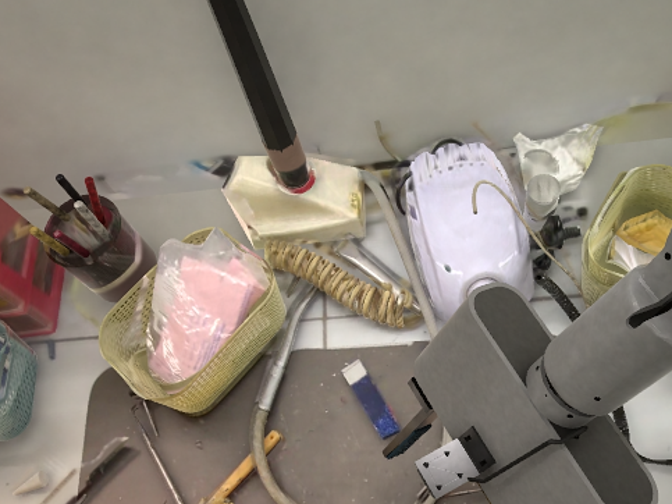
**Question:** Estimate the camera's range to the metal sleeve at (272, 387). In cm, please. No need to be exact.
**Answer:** I'd say 71 cm.

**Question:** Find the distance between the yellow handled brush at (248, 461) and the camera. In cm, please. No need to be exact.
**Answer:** I'd say 69 cm.

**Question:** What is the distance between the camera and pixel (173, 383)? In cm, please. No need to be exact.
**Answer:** Pixel (173, 383) sits about 71 cm away.

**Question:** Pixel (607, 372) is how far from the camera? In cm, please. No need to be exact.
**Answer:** 39 cm or so.

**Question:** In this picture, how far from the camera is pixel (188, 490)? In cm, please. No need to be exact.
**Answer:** I'd say 69 cm.

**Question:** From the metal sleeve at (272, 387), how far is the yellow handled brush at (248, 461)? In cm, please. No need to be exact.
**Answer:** About 7 cm, straight-line.

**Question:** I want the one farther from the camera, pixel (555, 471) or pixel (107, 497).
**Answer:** It would be pixel (107, 497).

